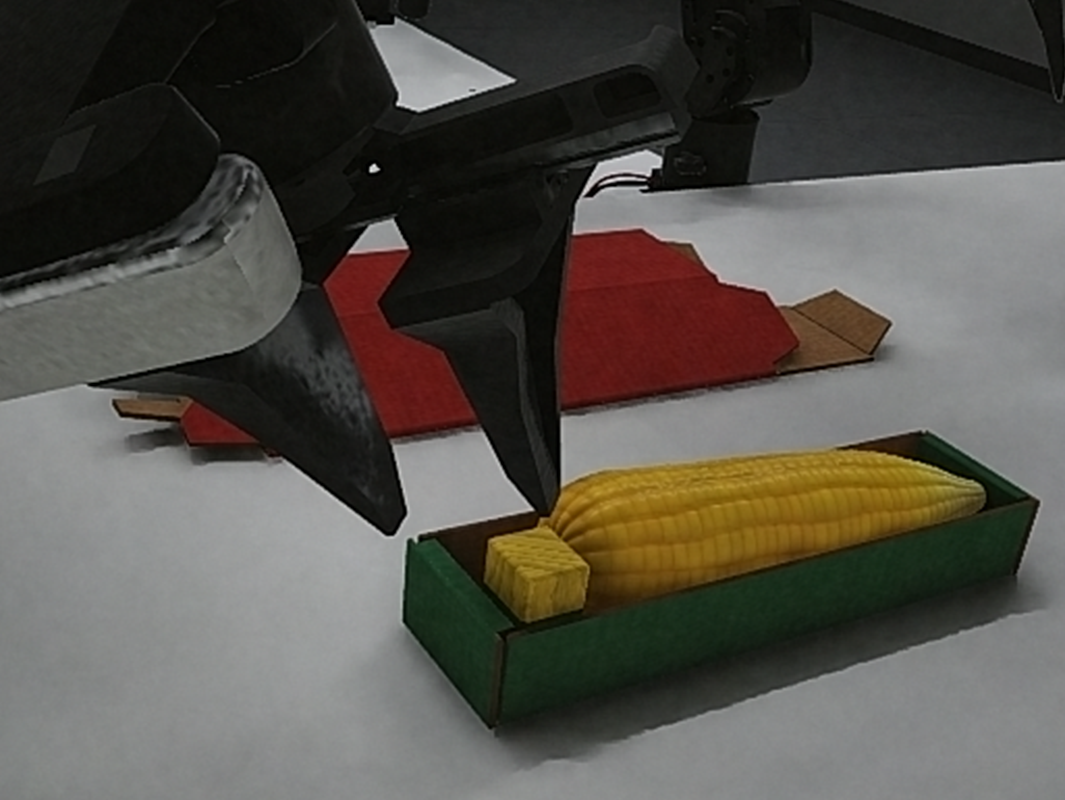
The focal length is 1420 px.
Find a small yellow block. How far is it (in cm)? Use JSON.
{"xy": [549, 593], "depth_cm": 41.2}
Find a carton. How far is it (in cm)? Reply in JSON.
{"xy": [644, 337], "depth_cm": 65.8}
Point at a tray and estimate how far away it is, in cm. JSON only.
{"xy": [648, 643], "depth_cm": 44.0}
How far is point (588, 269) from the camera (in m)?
0.691
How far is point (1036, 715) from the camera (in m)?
0.460
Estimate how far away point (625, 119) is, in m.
0.253
